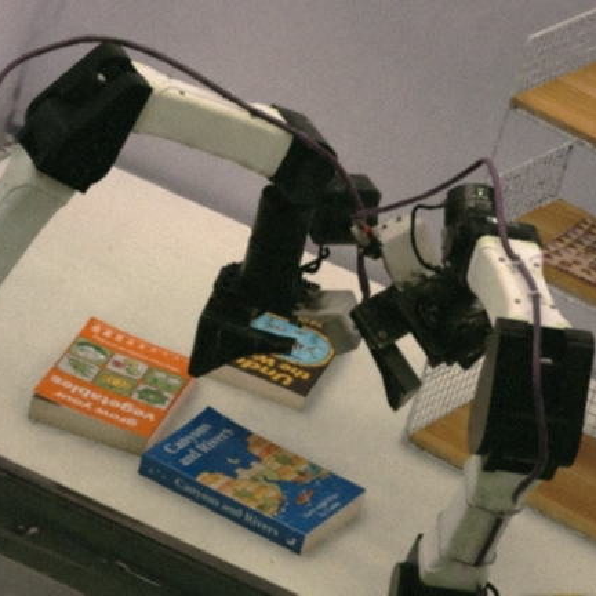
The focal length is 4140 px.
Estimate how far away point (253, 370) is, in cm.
445.6
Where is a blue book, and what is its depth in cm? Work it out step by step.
Position in the image: (185, 462)
Opposite edges: (168, 437), (341, 525)
Apparent size = sqrt((341 - 168)**2 + (525 - 437)**2) = 194 px
Actual size ~ 20.2 cm
Distance = focal length * actual size / apparent size = 4140 * 20.2 / 194 = 431.1 cm
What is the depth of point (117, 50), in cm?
406.5
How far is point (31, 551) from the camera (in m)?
4.044
